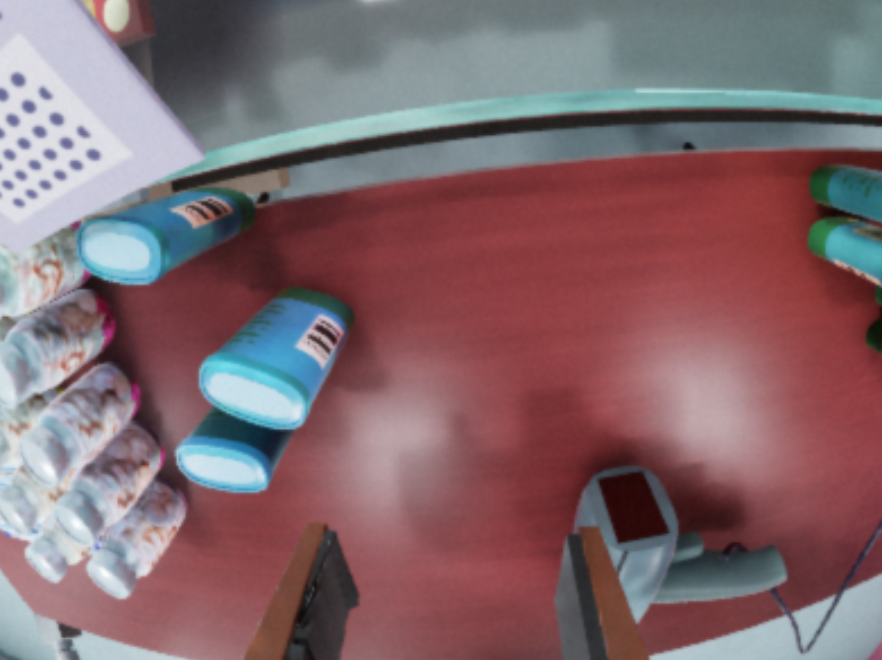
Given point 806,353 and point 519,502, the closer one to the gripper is point 519,502.
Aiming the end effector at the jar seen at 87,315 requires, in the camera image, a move up.
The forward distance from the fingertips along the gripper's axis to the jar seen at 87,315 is 11 centimetres.
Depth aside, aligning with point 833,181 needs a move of 17 centimetres right and 8 centimetres up.
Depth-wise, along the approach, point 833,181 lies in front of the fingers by 12 centimetres.
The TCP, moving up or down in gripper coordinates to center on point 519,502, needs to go 10 centimetres down.
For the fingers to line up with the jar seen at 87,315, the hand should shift 19 centimetres left.
